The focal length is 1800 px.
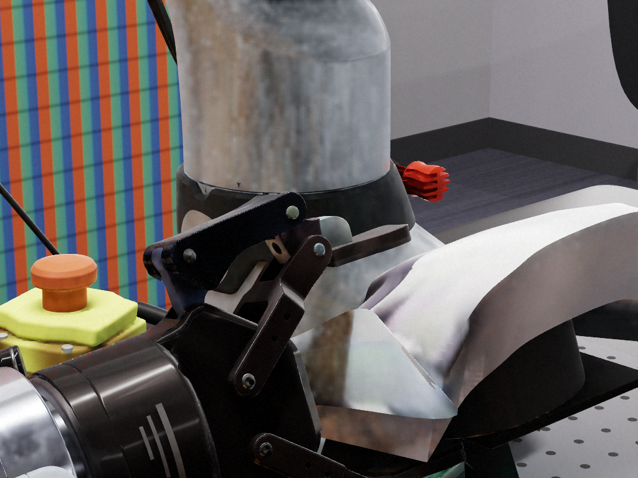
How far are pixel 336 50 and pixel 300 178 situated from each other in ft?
0.22

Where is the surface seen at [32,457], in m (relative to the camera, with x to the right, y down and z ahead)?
(-0.094, 0.072, 0.593)

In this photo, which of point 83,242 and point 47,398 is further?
point 83,242

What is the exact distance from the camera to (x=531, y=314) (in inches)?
27.83

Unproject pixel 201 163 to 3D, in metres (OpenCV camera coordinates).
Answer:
(-0.060, -0.039, 0.923)

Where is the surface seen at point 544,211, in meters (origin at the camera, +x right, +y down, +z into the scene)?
(0.198, -0.024, 1.582)

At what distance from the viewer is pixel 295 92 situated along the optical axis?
2.921 feet

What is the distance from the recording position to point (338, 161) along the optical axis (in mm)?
908

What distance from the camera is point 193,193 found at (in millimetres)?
927

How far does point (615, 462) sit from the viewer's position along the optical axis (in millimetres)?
1027

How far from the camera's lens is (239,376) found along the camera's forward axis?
0.66 metres

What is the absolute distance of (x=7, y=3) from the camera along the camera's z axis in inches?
68.60

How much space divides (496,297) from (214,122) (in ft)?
0.89

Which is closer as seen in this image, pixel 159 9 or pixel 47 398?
pixel 47 398

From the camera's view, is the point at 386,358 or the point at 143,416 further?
the point at 386,358

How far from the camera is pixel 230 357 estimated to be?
2.167ft

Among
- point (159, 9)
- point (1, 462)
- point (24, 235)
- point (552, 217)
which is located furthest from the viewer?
point (24, 235)

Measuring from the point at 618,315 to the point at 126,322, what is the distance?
405mm

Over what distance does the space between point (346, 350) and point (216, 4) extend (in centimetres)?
25.7

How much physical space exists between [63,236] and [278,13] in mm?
993

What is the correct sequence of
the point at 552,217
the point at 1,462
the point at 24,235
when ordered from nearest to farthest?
the point at 1,462 < the point at 552,217 < the point at 24,235

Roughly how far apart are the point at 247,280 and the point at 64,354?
21.3cm

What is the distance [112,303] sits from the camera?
1141 mm
